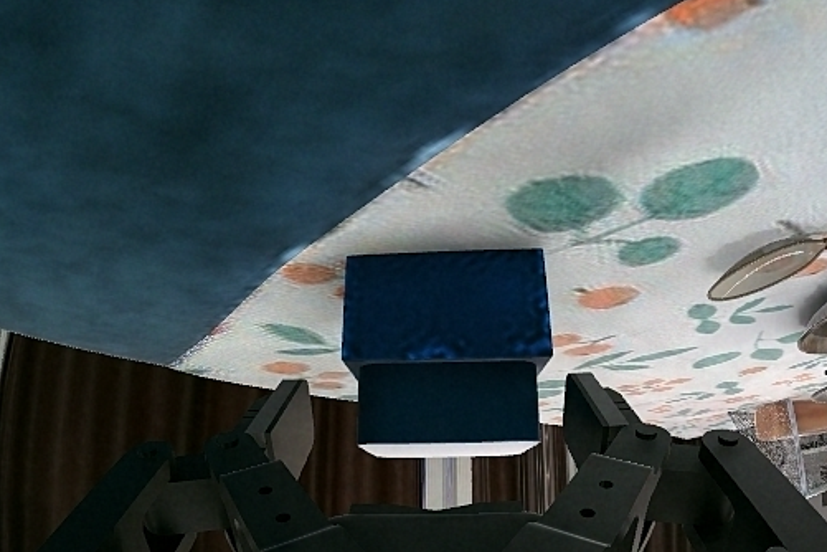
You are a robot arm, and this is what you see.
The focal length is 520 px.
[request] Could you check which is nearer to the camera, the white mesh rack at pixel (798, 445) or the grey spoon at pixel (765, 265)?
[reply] The grey spoon
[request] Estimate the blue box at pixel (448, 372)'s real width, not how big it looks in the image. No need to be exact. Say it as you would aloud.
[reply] Six centimetres
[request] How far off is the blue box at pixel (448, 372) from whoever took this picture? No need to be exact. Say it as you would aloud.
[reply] Fifteen centimetres
